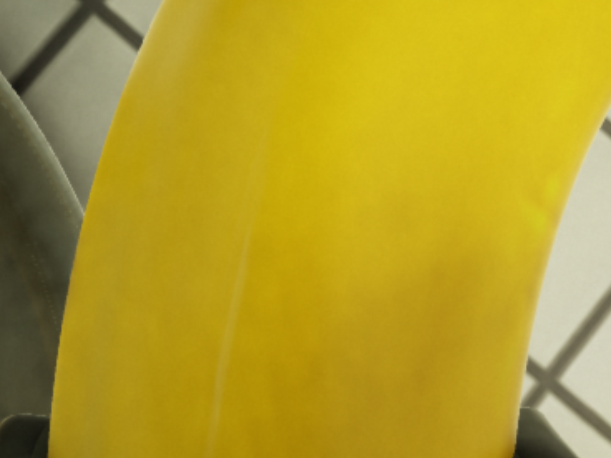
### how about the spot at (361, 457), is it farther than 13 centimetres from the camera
no

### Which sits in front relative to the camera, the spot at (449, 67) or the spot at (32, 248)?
the spot at (449, 67)

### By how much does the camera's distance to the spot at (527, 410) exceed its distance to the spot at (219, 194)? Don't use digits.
two centimetres

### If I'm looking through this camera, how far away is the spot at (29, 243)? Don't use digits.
nineteen centimetres

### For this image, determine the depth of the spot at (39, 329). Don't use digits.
nineteen centimetres

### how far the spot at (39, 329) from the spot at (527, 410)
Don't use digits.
ten centimetres

